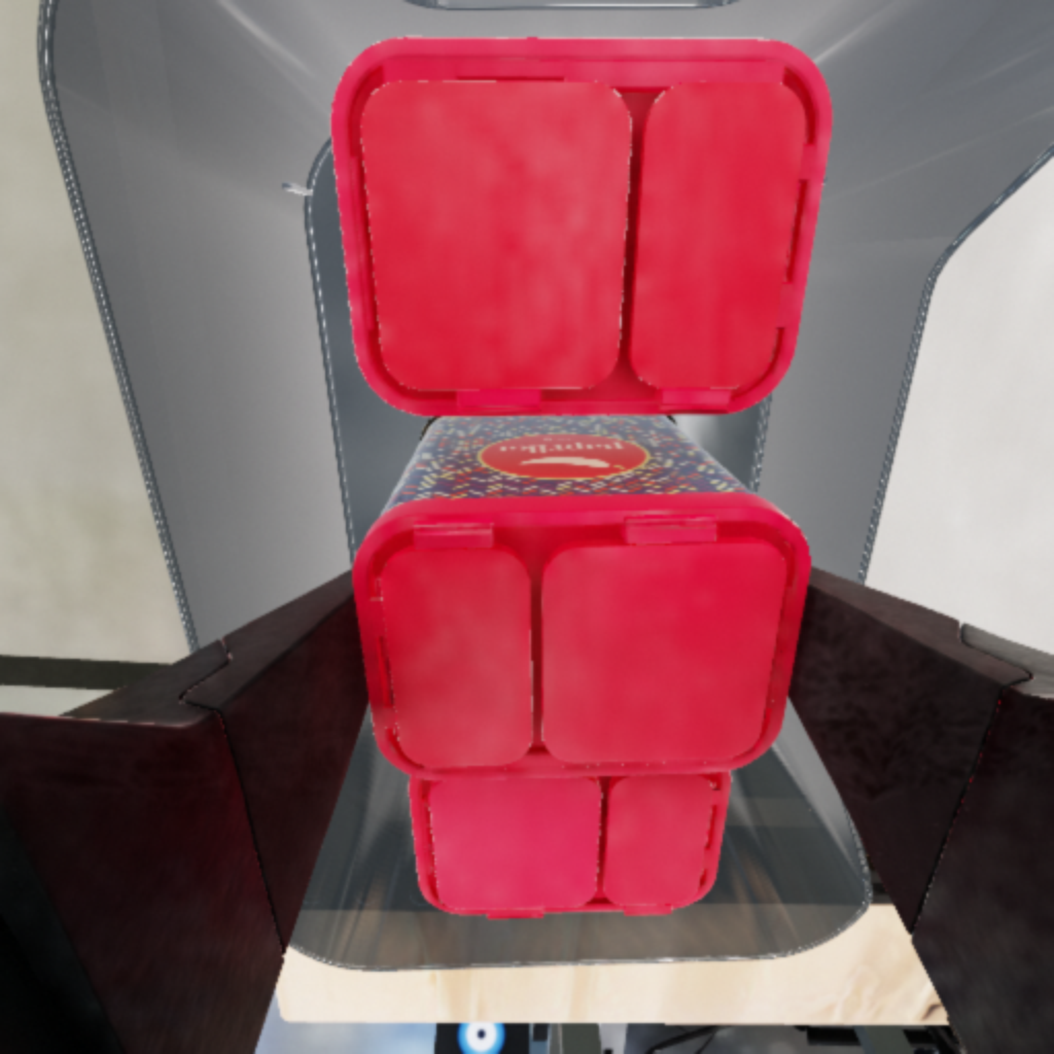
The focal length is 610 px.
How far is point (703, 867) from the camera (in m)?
0.133
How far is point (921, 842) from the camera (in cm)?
7.1
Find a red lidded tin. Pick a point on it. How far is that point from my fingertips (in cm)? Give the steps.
Where the fingertips would meet: at (569, 595), depth ≈ 11.1 cm
Red lidded tin: at (661, 633), depth ≈ 8.8 cm
Forward = object depth - fingertip depth = 8.8 - 11.1 = -2.3 cm
Right of the fingertips ≈ 1.2 cm
Down from the fingertips ≈ 0.3 cm
Distance = sqrt(forward^2 + right^2 + down^2) = sqrt((-2.3)^2 + 1.2^2 + 0.3^2) = 2.6 cm
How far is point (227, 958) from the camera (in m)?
0.061
